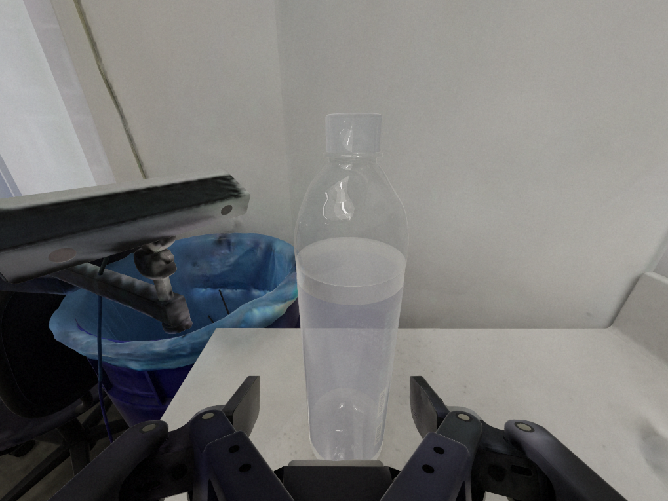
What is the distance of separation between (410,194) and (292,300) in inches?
14.31

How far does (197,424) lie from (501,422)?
308mm

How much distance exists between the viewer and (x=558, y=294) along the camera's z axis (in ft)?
1.410

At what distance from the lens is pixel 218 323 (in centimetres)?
44.8

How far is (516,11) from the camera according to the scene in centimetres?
36.5

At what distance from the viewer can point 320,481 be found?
0.069 m

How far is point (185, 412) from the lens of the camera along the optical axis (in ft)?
0.894

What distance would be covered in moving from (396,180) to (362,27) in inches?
12.91

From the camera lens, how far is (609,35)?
1.029ft

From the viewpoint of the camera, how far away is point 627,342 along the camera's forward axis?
0.362 meters

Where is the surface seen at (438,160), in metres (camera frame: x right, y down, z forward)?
(0.212, -0.184, 0.505)

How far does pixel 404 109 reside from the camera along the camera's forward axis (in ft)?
1.715

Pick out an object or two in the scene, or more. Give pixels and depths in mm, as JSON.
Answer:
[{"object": "clear water bottle", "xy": [337, 228], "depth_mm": 124}]

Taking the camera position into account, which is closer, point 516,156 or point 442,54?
point 516,156

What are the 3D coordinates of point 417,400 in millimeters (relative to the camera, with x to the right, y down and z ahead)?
(42, 75, 124)

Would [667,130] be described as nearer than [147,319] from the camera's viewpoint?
Yes

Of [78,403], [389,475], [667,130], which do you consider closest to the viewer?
[389,475]

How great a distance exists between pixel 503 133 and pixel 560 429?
417mm
